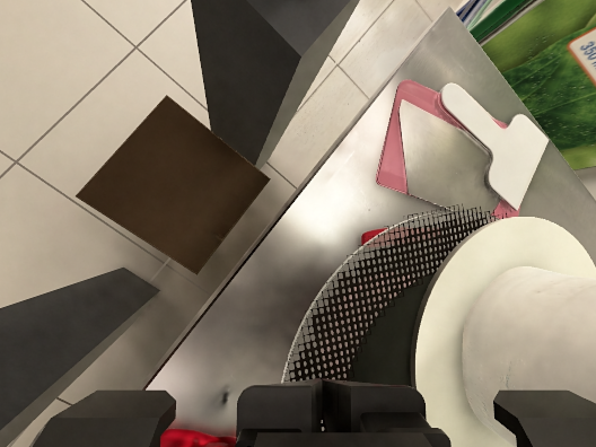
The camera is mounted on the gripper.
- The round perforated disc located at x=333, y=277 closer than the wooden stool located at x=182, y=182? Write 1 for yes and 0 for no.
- 1
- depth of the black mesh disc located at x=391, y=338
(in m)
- 0.178m
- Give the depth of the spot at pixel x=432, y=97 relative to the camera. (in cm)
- 31.0cm
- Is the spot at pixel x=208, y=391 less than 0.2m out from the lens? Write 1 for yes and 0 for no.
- 0
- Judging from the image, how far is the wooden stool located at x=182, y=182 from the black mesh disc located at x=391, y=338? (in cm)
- 50.2cm
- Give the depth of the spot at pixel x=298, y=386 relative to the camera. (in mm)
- 99mm
